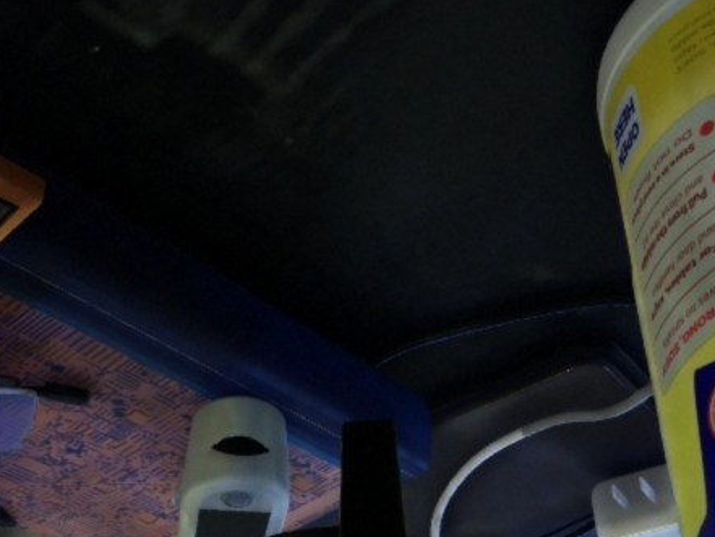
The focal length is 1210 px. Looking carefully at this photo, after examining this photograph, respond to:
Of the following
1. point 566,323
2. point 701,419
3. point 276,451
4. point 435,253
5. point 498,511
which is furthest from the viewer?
point 498,511

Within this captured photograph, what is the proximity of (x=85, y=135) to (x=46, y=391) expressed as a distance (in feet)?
0.28

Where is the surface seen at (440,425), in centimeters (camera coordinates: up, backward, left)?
(-6.4, -49.5, -3.4)

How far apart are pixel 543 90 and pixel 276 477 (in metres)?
0.15

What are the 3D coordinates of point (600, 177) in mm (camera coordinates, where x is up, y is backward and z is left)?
(30, -404, -81)

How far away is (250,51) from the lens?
36.1 centimetres

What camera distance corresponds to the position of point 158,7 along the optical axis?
348 mm

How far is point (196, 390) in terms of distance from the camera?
1.337ft

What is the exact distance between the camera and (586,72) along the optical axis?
1.210 ft

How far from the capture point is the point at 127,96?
37.4 cm

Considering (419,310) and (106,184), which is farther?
(419,310)

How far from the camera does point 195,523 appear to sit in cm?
40.5

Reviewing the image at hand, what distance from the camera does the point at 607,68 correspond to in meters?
0.35

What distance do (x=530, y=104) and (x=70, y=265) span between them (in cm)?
14.9

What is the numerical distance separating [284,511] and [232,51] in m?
0.15

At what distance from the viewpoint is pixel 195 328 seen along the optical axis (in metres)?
0.39

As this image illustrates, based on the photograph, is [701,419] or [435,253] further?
[435,253]
